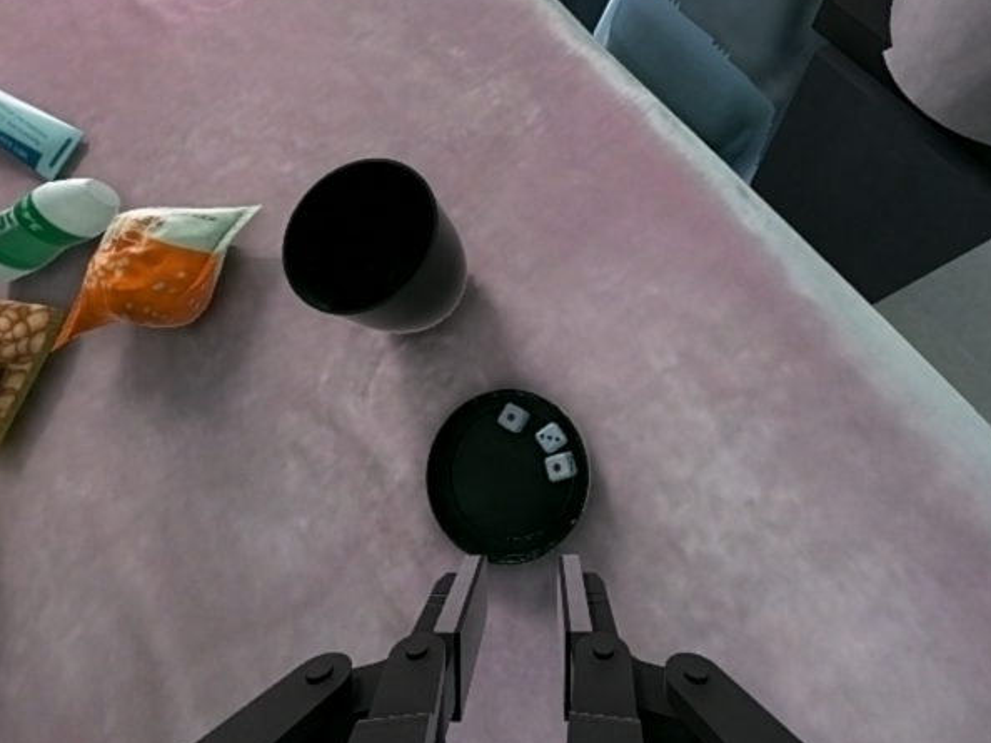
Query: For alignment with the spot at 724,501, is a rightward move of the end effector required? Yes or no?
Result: Yes
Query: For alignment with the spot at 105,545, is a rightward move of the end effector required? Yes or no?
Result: No
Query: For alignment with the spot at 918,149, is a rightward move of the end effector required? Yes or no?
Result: Yes
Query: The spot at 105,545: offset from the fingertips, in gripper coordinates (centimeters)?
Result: Left 26.0 centimeters, down 4.5 centimeters and forward 11.7 centimeters
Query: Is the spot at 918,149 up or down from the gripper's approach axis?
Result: Up
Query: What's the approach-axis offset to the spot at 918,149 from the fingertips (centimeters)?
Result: About 9.7 centimeters
